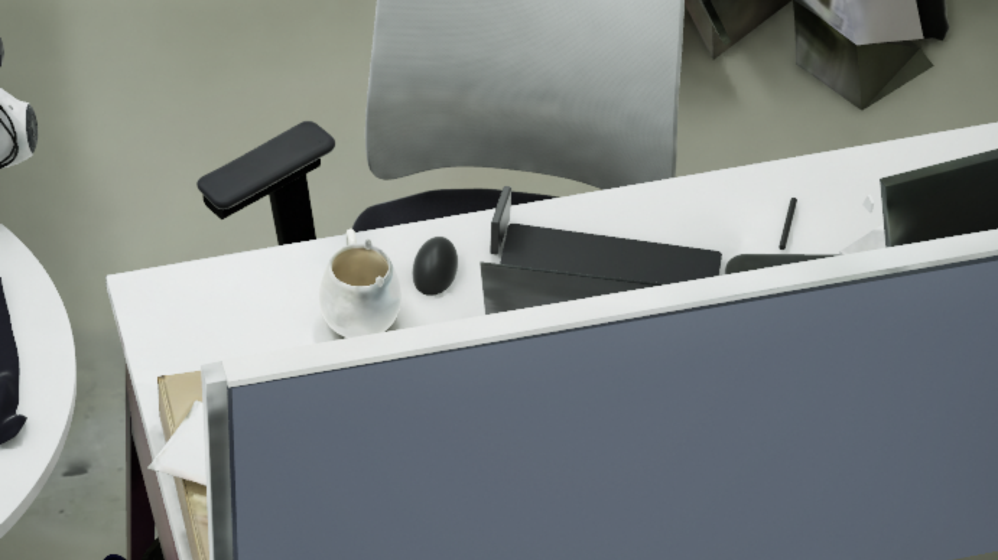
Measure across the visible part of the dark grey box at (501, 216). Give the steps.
Real size ≈ 9.6 cm
Edge pixels: (489, 253), (511, 189)
Size in pixels = √((511 − 489)² + (253 − 189)²) = 68 px
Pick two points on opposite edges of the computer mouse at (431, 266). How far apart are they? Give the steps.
Real size ≈ 6.3 cm
Edge pixels: (413, 266), (457, 266)
Size in pixels = 457 − 413 = 44 px
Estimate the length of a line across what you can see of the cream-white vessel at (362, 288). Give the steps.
Real size ≈ 12.7 cm
Edge pixels: (335, 331), (385, 252)
Size in pixels = √((385 − 335)² + (331 − 252)²) = 93 px
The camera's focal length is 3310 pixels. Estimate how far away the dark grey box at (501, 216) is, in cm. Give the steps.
Depth = focal length × real size / size in pixels = 3310 × 9.6 / 68 = 467.3 cm
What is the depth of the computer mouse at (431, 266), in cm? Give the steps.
Depth = focal length × real size / size in pixels = 3310 × 6.3 / 44 = 473.9 cm
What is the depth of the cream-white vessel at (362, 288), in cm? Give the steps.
Depth = focal length × real size / size in pixels = 3310 × 12.7 / 93 = 452.0 cm
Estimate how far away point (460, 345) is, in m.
3.722
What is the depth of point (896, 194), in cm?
403.8
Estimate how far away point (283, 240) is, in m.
4.943
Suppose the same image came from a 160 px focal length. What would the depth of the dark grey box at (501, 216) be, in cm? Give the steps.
Depth = focal length × real size / size in pixels = 160 × 9.6 / 68 = 22.6 cm
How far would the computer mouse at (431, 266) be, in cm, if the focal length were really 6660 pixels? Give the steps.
Depth = focal length × real size / size in pixels = 6660 × 6.3 / 44 = 953.6 cm
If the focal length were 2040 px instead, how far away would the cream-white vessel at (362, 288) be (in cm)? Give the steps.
Depth = focal length × real size / size in pixels = 2040 × 12.7 / 93 = 278.6 cm
